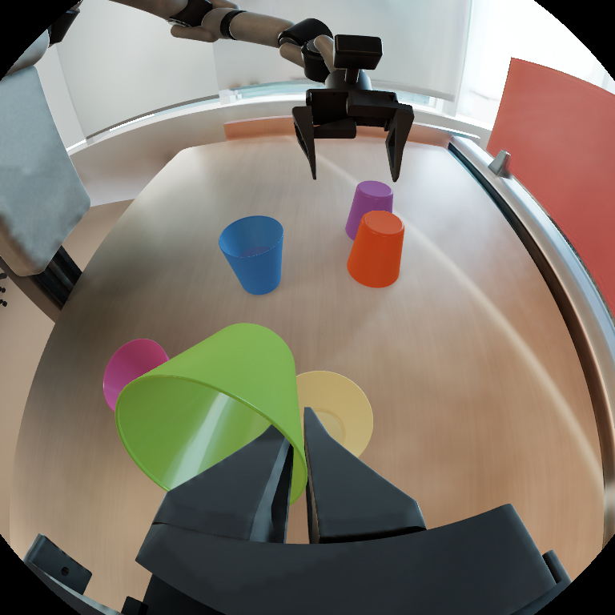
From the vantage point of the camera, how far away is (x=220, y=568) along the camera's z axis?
0.025m

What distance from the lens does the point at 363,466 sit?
0.054 m

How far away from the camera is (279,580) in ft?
0.080

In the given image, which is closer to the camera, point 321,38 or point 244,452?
point 244,452

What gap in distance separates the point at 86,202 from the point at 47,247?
4.24 inches

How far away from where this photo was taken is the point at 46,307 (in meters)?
0.354

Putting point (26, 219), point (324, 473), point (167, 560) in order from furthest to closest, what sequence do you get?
point (26, 219)
point (324, 473)
point (167, 560)

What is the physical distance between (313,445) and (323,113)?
32.8 cm

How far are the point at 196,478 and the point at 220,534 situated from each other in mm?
18

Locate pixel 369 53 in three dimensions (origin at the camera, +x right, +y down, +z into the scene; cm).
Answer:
(5.2, -21.5, 14.4)

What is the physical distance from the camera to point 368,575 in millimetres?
24

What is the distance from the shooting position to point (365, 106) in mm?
213

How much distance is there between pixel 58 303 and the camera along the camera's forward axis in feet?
1.156

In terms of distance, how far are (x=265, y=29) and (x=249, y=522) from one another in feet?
1.622

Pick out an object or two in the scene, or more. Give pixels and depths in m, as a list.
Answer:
- orange-red plastic cup (370, 261): 0.323 m
- blue plastic cup (259, 273): 0.304 m

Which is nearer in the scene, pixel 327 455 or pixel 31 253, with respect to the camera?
pixel 327 455

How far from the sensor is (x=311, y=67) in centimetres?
24.0

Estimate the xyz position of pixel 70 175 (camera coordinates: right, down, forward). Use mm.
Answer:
(-359, -200, 247)
